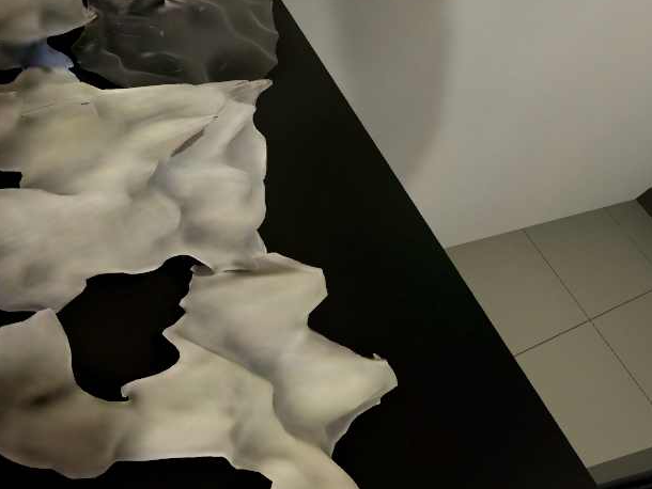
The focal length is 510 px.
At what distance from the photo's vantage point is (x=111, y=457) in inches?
4.11

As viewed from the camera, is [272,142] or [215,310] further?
[272,142]

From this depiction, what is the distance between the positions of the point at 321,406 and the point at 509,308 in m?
1.495

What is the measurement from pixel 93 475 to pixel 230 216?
0.071 metres

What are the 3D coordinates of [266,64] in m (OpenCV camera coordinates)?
(-0.026, -0.080, 0.224)

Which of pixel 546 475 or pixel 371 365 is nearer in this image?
pixel 371 365

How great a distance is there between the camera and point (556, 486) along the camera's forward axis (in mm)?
170

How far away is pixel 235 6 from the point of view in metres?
0.234

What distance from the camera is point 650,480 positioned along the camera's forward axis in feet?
1.478

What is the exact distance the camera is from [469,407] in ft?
0.572

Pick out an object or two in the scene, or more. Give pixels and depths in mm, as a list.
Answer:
- large tissue [96, 173]: 129 mm

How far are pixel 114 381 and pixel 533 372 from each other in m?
1.455

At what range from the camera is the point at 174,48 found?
0.680 ft

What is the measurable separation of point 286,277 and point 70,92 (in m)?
0.083

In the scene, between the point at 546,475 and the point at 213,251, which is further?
the point at 546,475

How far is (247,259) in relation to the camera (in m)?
0.148

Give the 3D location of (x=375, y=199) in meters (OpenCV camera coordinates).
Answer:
(0.021, -0.020, 0.217)

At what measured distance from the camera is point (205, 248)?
143 millimetres
